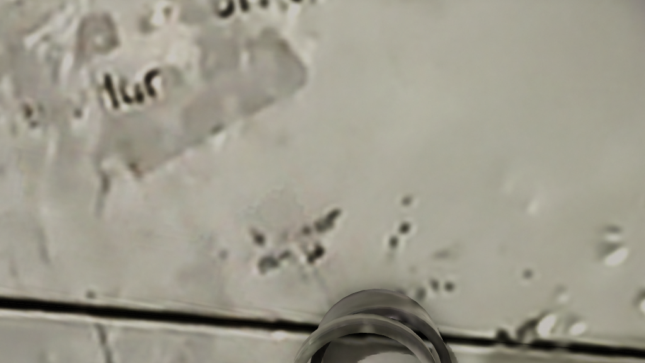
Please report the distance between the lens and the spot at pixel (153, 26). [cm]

about 12.6 cm

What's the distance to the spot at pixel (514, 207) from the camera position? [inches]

about 4.9 in

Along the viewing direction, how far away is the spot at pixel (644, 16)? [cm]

about 12.2 cm

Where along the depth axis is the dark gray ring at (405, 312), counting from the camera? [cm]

about 11.3 cm

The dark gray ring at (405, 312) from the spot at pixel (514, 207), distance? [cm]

about 3.4 cm

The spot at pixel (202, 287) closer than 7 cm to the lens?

nope

